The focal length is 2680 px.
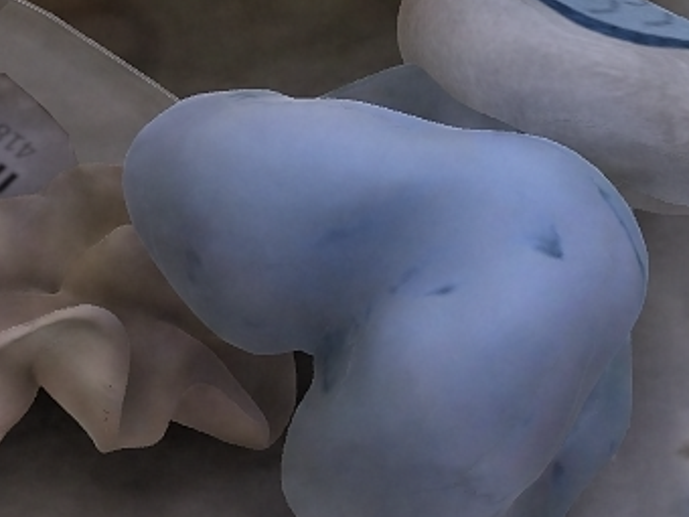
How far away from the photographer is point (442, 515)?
1.146ft

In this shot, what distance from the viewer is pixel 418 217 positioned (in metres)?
0.35

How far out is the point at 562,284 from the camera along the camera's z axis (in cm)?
34.1

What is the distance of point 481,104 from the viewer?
381 mm

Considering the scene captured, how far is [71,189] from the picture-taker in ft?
1.33

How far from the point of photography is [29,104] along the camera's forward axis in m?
0.43

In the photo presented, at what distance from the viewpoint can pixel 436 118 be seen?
1.274 feet

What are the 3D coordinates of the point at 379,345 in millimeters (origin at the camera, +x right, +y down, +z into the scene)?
(5, 11, 345)

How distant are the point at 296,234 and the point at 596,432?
0.186 ft

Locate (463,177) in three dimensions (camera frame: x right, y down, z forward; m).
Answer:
(0.015, -0.011, 0.350)

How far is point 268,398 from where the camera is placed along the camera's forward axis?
0.41 m

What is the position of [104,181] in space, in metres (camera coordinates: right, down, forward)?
(-0.036, -0.012, 0.405)

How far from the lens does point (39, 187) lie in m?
0.42
